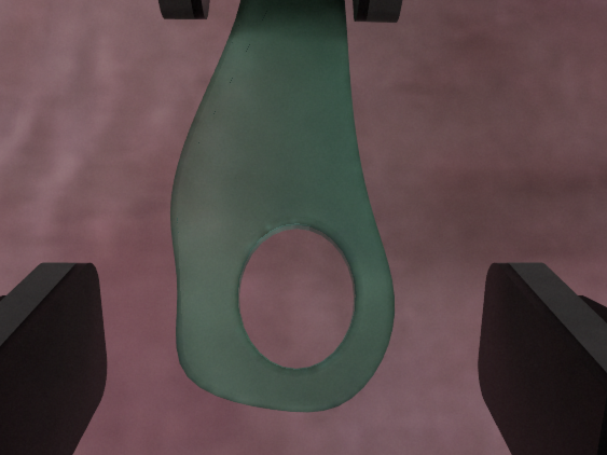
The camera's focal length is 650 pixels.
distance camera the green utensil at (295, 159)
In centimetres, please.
Roughly 10.3 cm.

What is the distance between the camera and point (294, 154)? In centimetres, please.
Somewhere near 10.3 cm.

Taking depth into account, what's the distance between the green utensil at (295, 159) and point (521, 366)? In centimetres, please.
About 4.5 cm, straight-line.

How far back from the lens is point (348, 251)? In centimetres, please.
10.0 cm or so.

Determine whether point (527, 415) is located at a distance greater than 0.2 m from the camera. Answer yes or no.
No

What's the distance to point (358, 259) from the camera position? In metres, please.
0.100 m, roughly.

